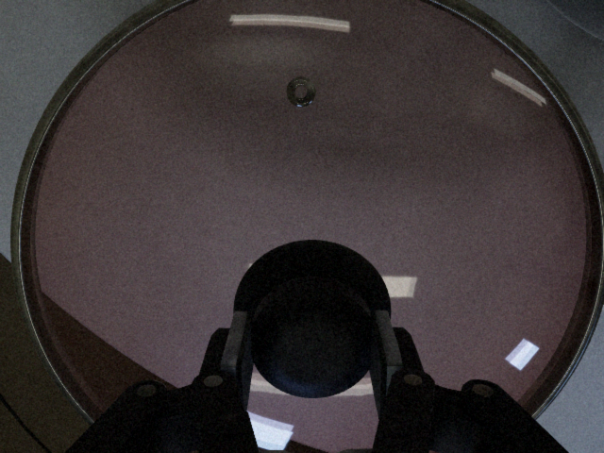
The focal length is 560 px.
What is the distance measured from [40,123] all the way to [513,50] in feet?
0.579

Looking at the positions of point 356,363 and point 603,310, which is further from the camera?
point 603,310

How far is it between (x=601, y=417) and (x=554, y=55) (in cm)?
24.9

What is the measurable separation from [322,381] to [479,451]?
0.059 meters

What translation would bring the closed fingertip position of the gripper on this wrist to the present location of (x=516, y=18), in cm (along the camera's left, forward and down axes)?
(-11.1, 9.1, -14.8)

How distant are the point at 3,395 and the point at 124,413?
134.7cm

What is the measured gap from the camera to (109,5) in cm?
30.2

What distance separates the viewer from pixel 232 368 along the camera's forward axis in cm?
16.8

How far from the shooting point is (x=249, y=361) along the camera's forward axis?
0.624 ft

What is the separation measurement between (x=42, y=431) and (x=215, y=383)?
1368 millimetres

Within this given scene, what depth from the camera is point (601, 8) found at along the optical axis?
0.220 metres

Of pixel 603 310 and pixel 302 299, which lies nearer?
pixel 302 299

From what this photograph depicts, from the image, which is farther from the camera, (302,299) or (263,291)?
(263,291)

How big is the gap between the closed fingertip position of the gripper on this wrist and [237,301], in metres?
0.030

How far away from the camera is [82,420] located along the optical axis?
1.304 metres

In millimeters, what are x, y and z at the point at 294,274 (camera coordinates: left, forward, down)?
(3, 206, 17)

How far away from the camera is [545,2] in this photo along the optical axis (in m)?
0.296

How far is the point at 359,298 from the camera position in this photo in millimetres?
196

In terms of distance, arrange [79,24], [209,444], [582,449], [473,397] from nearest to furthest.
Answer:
[209,444] < [473,397] < [79,24] < [582,449]

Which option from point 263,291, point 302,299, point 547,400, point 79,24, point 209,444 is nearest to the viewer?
point 209,444

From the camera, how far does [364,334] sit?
0.191m

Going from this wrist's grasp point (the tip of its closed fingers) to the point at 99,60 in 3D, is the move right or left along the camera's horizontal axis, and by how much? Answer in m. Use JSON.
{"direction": "left", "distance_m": 0.077}

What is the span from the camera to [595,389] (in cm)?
38.0

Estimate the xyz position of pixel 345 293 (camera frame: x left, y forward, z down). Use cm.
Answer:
(-1.5, 19.1, 2.3)

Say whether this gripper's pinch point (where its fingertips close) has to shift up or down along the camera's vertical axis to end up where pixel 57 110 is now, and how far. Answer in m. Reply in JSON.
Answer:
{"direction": "up", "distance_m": 0.081}

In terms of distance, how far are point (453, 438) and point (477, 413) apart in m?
0.013

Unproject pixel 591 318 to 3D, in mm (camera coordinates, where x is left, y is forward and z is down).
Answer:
(-123, 239, 39)
